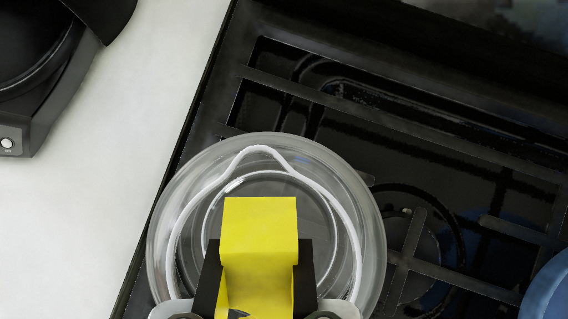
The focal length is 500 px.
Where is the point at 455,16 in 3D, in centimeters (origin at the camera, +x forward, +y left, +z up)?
(31.4, -10.8, 9.0)

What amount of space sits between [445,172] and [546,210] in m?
0.098

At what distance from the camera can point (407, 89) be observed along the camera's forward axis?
0.444m

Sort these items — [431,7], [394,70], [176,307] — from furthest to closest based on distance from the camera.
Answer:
[394,70] > [431,7] > [176,307]

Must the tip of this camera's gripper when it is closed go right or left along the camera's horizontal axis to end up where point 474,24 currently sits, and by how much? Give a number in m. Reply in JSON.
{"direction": "right", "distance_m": 0.129}

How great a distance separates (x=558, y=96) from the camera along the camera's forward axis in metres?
0.415

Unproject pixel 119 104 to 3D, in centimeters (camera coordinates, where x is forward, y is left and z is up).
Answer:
(42.9, 14.2, 4.8)

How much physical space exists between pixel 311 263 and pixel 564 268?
0.791ft

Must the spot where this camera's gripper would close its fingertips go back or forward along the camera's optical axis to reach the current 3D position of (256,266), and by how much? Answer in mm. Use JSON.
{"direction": "back", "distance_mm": 19}

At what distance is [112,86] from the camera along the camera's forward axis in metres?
0.430

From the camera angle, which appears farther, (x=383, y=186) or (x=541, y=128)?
(x=383, y=186)

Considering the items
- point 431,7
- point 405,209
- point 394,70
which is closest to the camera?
point 431,7

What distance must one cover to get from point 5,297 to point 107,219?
0.349ft

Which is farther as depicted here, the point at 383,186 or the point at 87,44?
the point at 383,186

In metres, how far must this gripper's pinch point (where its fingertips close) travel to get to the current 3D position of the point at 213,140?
0.237

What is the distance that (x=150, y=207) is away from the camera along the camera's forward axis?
1.390ft

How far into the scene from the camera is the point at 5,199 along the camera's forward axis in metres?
0.424

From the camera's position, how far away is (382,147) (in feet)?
1.497

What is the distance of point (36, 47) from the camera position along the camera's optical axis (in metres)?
0.387

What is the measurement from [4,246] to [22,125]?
10.9 centimetres

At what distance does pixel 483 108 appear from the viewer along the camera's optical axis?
404 millimetres

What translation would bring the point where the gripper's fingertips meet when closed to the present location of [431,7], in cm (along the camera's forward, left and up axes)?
(14.0, -10.1, 13.3)

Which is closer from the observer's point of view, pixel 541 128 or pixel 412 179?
pixel 541 128

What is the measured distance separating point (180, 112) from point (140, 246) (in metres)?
0.120

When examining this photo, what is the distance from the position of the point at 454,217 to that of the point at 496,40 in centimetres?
16.5

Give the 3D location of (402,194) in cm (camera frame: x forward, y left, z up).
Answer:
(45.0, -10.7, -3.2)

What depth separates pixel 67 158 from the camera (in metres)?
0.426
